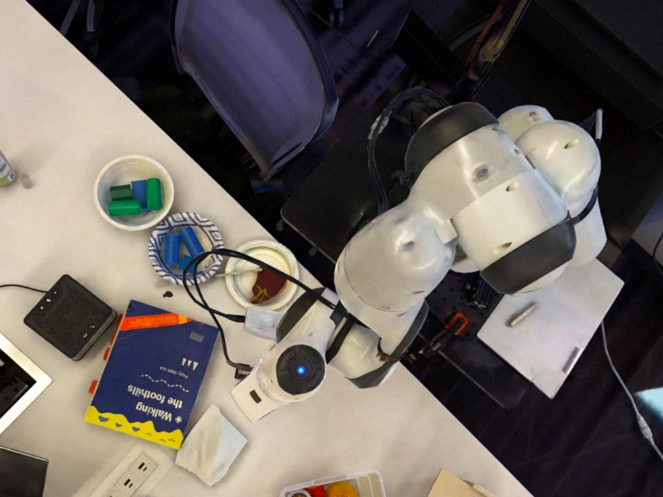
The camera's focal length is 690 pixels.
At what distance from the camera does the white tissue at pixel x=213, y=459 appear?
Roughly 131 cm
What is the direct line distance between pixel x=497, y=306 and the blue book at pixel x=136, y=374?
Roughly 71 cm
how far away is the white tissue at pixel x=213, y=459 from pixel x=177, y=428
Roughly 9 cm
Is it the case that pixel x=497, y=306 lies farther from the camera than pixel x=271, y=270?
Yes
